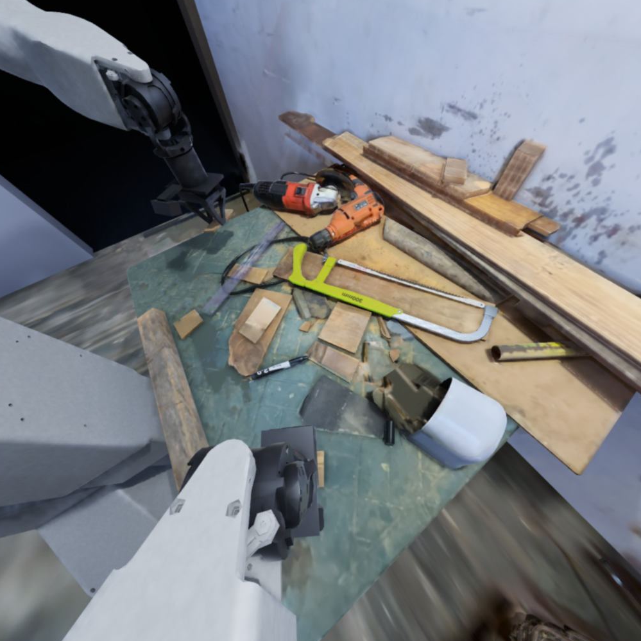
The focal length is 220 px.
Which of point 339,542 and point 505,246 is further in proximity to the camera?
point 505,246

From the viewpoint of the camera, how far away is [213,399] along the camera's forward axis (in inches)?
16.37

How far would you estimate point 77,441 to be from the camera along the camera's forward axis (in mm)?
321

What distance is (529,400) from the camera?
0.362m

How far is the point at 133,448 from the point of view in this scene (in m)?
0.413

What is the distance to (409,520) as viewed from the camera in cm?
30.7

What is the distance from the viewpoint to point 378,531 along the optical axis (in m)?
0.304

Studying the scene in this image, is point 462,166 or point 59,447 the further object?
point 462,166

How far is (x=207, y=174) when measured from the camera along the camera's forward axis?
473mm

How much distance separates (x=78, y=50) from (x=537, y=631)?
4.609 feet

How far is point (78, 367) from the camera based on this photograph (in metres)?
0.384

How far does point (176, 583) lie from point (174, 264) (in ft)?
2.206

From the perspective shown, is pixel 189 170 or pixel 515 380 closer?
pixel 515 380

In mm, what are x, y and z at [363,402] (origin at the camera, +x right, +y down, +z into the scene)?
(74, 140, 386)

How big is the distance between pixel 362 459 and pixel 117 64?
672mm

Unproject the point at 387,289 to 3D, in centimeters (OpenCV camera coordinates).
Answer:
(14.8, -6.9, 49.0)

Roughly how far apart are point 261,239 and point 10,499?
640 millimetres
